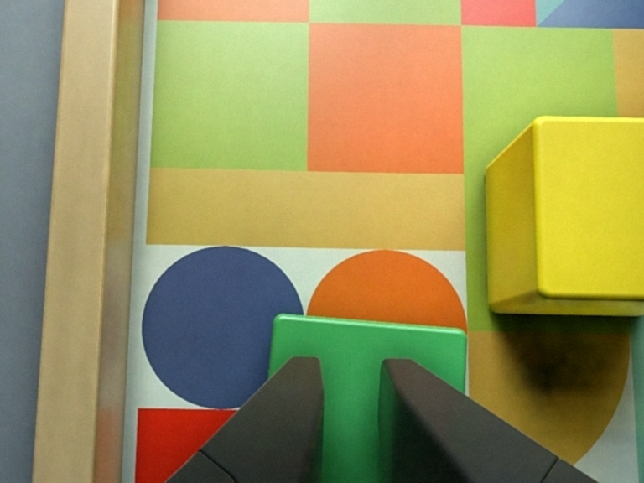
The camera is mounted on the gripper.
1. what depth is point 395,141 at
Somewhere near 14.8cm.
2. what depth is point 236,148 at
Somewhere near 14.6cm.
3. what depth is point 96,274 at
Somewhere near 11.9cm.
